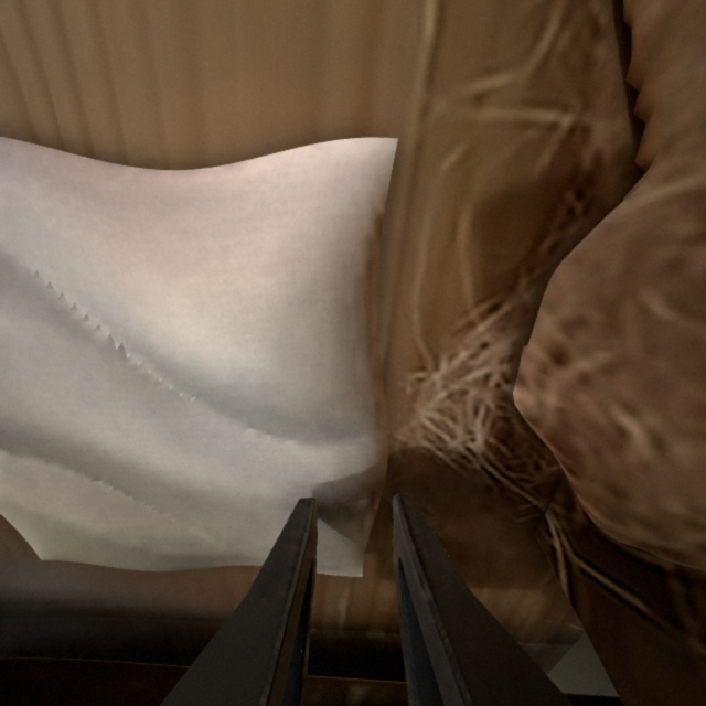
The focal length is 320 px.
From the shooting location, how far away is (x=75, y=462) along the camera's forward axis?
0.096 m

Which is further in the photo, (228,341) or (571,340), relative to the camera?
(228,341)

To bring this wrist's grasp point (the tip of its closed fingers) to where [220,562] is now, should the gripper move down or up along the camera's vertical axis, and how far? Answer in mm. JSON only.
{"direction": "down", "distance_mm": 32}

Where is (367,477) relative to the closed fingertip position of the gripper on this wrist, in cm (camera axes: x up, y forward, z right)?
(0.8, 0.3, 0.4)

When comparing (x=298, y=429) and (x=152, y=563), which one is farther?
(x=152, y=563)

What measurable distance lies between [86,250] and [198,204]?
0.027 m

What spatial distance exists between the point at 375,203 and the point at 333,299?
2.2 cm

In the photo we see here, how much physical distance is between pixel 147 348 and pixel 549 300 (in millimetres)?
90

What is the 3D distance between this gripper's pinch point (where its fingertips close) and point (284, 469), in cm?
2.4

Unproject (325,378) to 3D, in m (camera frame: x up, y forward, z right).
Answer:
(-0.007, 0.081, -0.007)

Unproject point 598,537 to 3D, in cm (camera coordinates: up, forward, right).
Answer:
(-5.2, 8.9, 6.9)

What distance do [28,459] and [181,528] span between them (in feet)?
0.164

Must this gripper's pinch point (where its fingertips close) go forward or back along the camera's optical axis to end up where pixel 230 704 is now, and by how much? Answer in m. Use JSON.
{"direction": "back", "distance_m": 0.054}

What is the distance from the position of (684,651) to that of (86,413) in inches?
5.84

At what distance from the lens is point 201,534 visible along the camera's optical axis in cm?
11.1

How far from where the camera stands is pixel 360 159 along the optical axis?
0.062 m

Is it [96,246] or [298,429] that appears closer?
[96,246]

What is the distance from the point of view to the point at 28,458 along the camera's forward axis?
3.78 inches

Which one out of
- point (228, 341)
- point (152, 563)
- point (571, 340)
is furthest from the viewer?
point (152, 563)

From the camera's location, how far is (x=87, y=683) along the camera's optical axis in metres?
0.126

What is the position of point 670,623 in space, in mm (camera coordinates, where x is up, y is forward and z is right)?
(-59, 69, 69)

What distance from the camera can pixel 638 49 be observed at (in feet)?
0.163

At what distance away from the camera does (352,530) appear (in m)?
0.110

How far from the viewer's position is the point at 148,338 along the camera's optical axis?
7.6 cm

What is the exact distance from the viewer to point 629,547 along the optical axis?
0.080 m

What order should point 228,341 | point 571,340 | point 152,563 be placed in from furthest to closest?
point 152,563
point 228,341
point 571,340

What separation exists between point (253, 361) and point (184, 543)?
0.268 feet
